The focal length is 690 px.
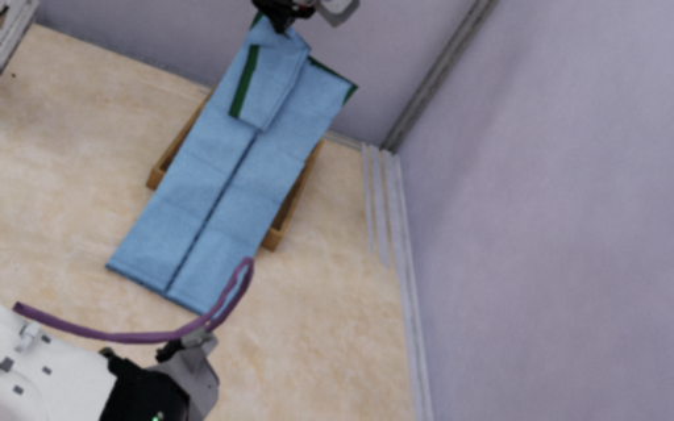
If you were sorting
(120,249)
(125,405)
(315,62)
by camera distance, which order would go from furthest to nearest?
(315,62) > (120,249) > (125,405)

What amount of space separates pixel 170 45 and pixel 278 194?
0.44m

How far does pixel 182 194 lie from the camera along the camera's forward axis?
104.0 cm

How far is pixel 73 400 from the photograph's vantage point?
37.2 cm

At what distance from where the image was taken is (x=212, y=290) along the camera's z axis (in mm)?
979

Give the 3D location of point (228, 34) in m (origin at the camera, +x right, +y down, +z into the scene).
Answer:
(-0.205, -0.331, 1.301)

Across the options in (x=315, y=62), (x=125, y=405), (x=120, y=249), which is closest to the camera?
(x=125, y=405)

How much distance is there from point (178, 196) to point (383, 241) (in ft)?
1.27

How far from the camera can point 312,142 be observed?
106.4cm

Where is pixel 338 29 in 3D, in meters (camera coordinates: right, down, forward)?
(0.004, -0.340, 1.298)

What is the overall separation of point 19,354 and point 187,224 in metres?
0.67

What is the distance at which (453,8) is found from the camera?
50.12 inches

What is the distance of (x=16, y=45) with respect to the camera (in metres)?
1.17

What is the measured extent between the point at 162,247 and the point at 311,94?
1.035 ft

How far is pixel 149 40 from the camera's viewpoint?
4.280 feet

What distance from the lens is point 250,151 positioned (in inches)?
41.28

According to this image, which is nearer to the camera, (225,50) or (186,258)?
(186,258)

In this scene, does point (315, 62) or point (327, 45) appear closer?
point (315, 62)

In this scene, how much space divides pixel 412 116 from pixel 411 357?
21.32 inches

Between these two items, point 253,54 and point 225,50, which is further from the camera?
point 225,50

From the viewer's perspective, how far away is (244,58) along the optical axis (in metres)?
1.01

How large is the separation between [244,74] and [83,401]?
707mm

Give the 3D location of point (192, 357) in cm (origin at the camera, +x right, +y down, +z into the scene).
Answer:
(-11.2, 11.5, 53.9)
